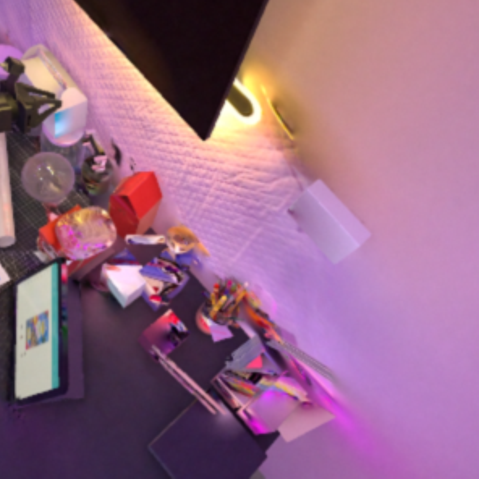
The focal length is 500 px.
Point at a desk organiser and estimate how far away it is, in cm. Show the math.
Location: (227, 381)
Endpoints: (233, 364), (286, 417)
Apparent span = √((286 − 233)² + (417 − 364)²) = 75 px
True span ≈ 15.6 cm
Depth = focal length × true span / apparent span = 500 × 15.6 / 75 = 104.0 cm
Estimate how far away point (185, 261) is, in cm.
114.1
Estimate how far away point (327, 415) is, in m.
1.062
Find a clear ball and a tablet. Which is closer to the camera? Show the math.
Clear ball: at (50, 173), depth ≈ 113.3 cm
Tablet: at (34, 337), depth ≈ 100.0 cm
Comparison: 100.0 < 113.3
Closer: tablet
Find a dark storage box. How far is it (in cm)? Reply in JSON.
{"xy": [228, 450], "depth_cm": 105.5}
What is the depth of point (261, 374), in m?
1.111
